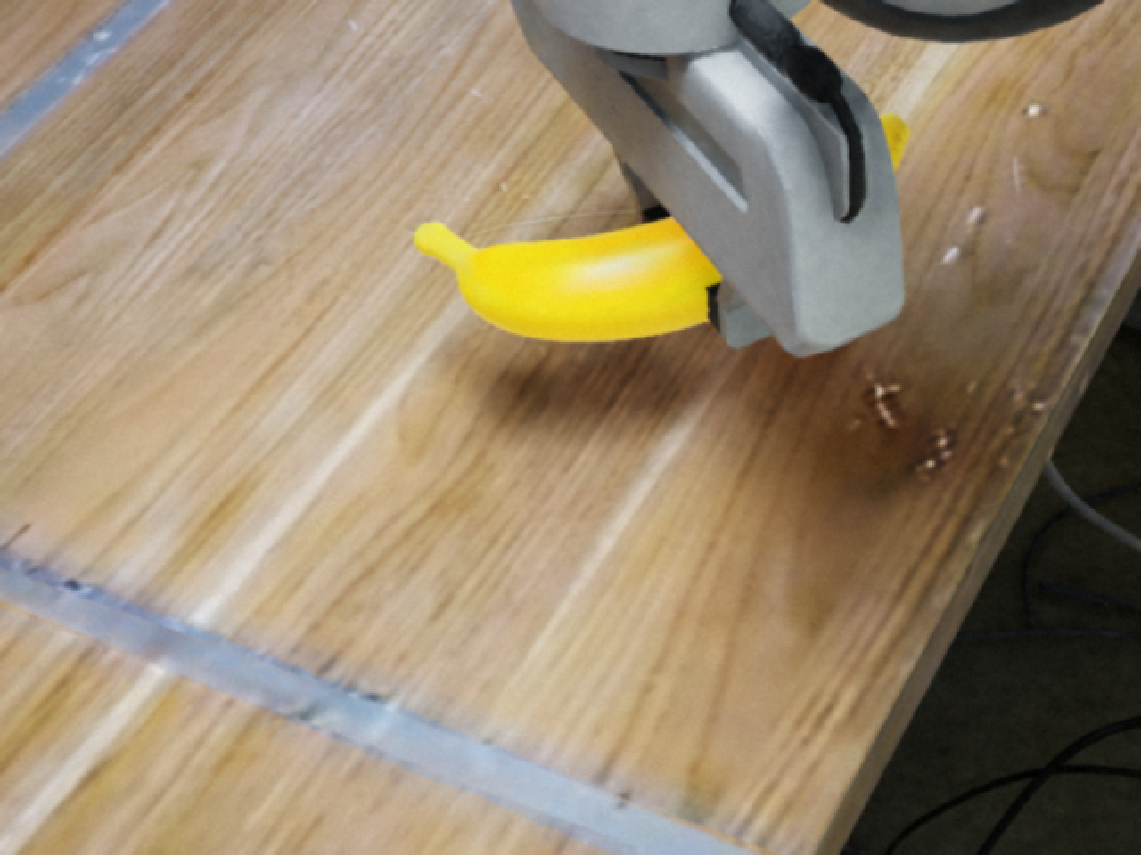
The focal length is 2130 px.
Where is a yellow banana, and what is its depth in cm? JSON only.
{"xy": [555, 284], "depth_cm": 68.3}
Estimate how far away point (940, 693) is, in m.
1.727
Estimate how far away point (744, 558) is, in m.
0.688
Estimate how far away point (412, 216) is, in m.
0.837
